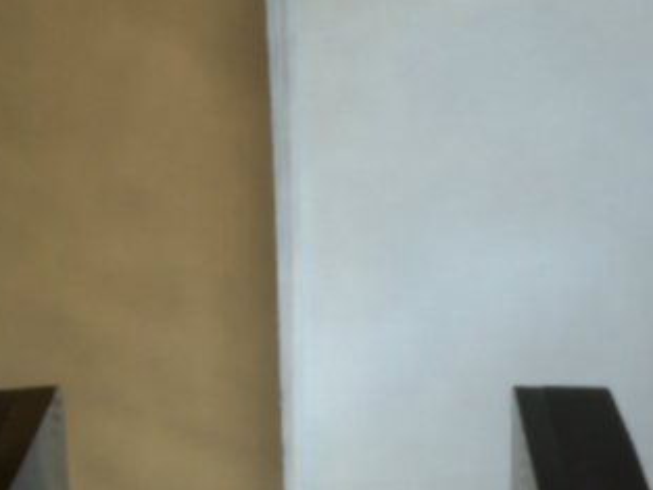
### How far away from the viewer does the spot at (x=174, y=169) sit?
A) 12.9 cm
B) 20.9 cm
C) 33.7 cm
B

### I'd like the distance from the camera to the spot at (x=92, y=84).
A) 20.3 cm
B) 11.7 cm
A

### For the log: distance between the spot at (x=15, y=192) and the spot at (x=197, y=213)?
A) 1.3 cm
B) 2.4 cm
B

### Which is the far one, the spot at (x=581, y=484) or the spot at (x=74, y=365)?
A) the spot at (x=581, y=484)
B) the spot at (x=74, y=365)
B

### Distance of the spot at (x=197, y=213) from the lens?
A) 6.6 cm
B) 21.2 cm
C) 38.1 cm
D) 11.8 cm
B

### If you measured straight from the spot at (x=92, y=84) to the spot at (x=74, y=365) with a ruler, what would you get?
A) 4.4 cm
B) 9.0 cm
A

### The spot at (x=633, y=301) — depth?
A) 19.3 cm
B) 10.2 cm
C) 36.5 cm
A

